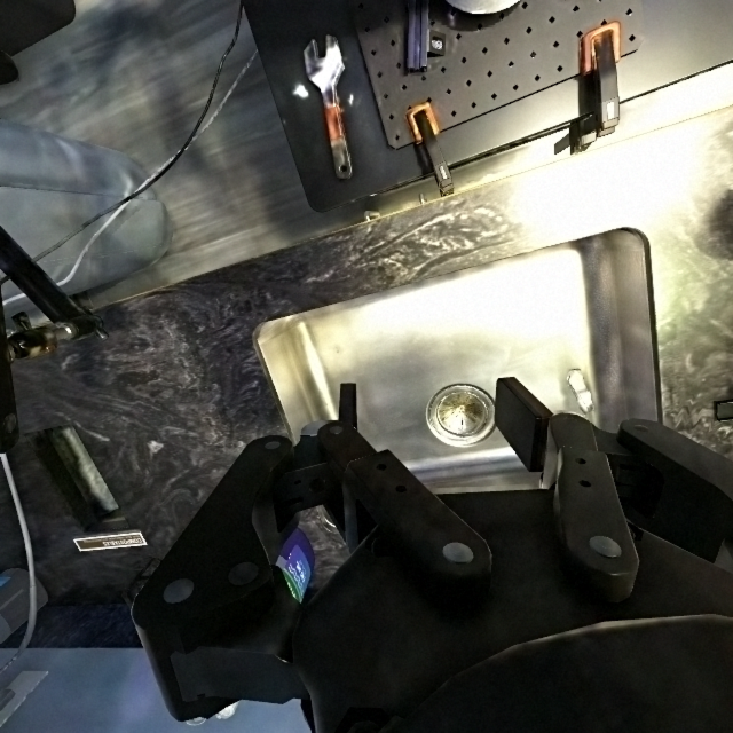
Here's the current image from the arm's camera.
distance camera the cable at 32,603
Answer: 76.6cm
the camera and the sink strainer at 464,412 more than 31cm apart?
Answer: Yes
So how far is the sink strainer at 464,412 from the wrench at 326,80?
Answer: 57.3cm
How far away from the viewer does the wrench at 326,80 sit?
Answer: 51.9cm
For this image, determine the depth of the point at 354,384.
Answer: 15.7cm
